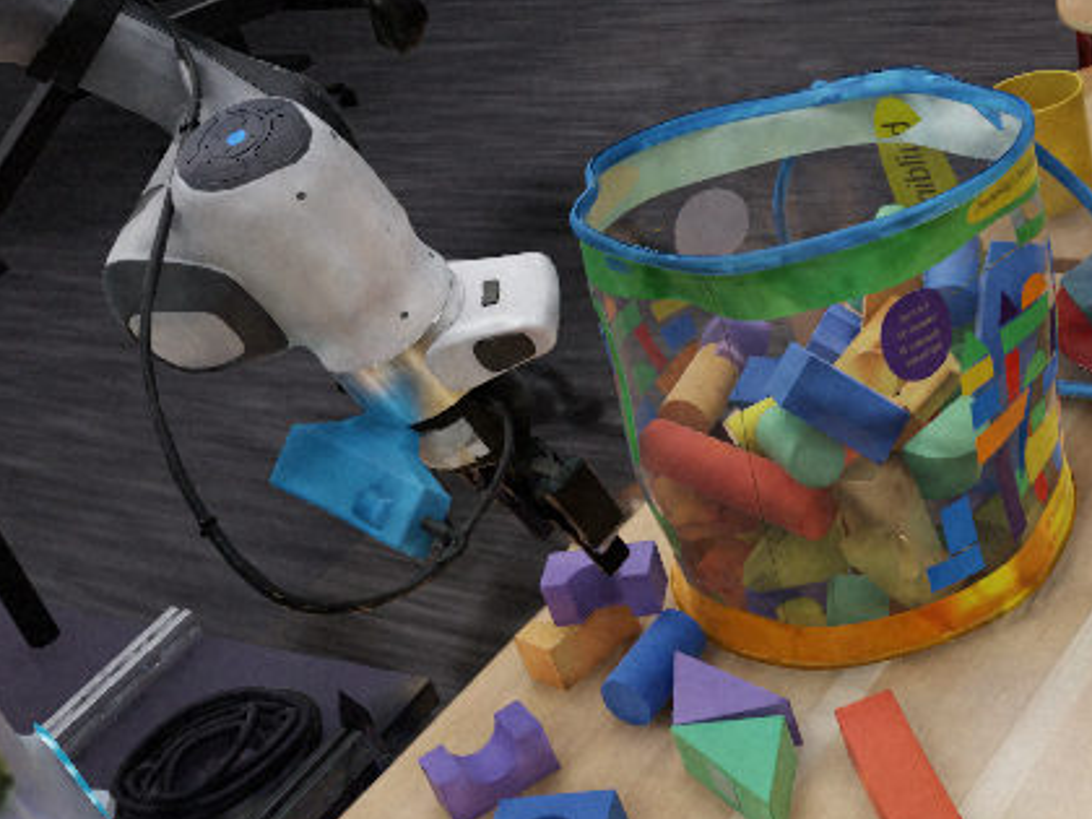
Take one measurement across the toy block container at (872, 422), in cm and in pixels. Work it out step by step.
Real size ≈ 40.2 cm
Edge pixels: (814, 83), (956, 639)
Apparent size = sqrt((956 - 814)^2 + (639 - 83)^2) = 574 px
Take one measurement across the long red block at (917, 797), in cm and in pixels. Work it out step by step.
Real size ≈ 4.2 cm
Edge pixels: (878, 817), (943, 785)
Apparent size = sqrt((943 - 878)^2 + (817 - 785)^2) = 72 px
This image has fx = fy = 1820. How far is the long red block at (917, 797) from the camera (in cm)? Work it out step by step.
Depth = focal length * real size / apparent size = 1820 * 4.2 / 72 = 106.2 cm
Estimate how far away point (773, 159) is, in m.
1.281
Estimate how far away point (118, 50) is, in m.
0.981
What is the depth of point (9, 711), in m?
1.563
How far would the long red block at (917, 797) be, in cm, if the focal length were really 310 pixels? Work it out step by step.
Depth = focal length * real size / apparent size = 310 * 4.2 / 72 = 18.1 cm
